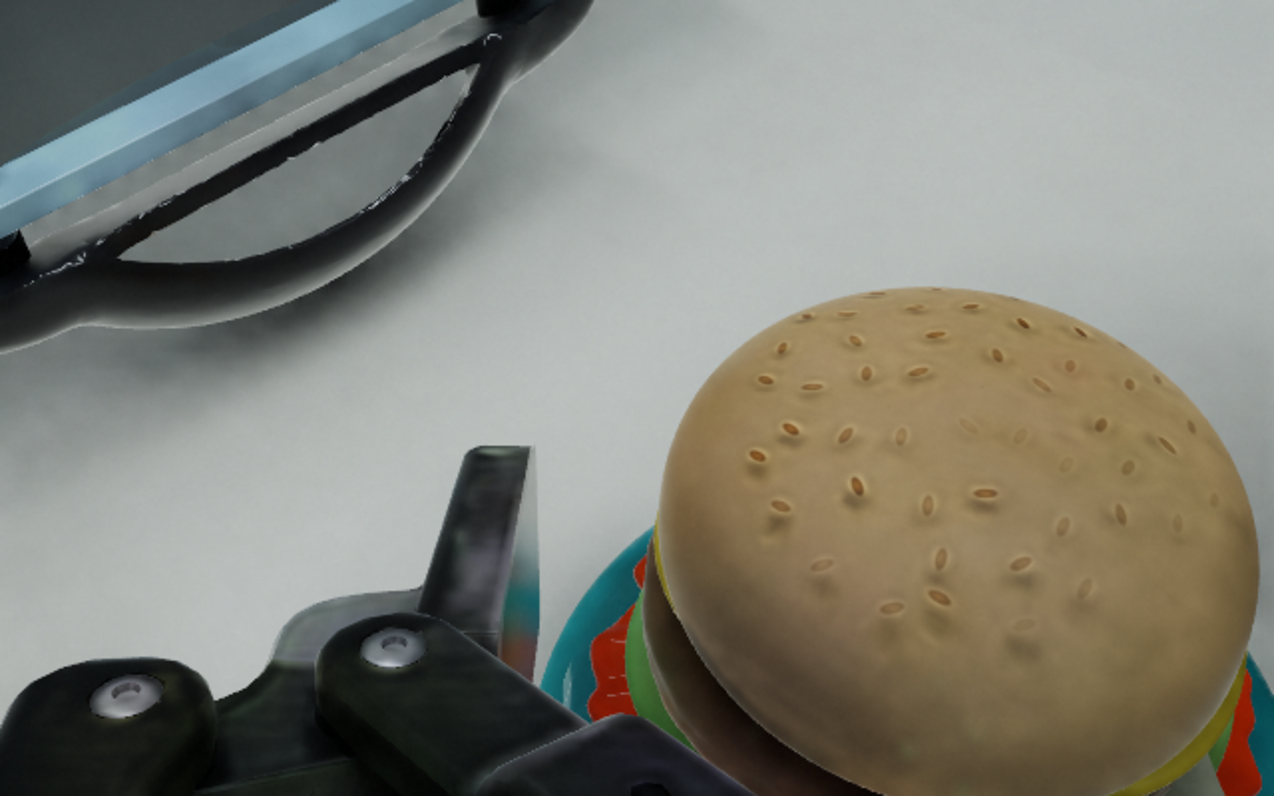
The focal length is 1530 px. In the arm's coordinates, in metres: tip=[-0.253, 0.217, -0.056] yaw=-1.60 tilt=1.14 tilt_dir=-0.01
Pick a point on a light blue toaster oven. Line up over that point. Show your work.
Light blue toaster oven: at (58, 140)
Spot straight below the gripper: (920, 516)
Gap right in the picture: about -0.122 m
Gap up in the picture: about 0.075 m
Picture right, in the arm's axes = (cos(yaw), sin(yaw)) = (cos(-1.60), sin(-1.60)) = (-0.029, -1.000)
Picture up, in the arm's axes = (-sin(yaw), cos(yaw)) = (1.000, -0.029)
Move = gap right * picture right + gap up * picture up = -0.122 * (-0.029, -1.000) + 0.075 * (1.000, -0.029) = (0.079, 0.120) m
Target = tip + move = (-0.253, 0.217) + (0.079, 0.120) = (-0.174, 0.337) m
Length of the move = sqrt(0.079^2 + 0.120^2) = 0.144 m
Lined up before moving (within 0.02 m)? 0.144 >= 0.02, so no
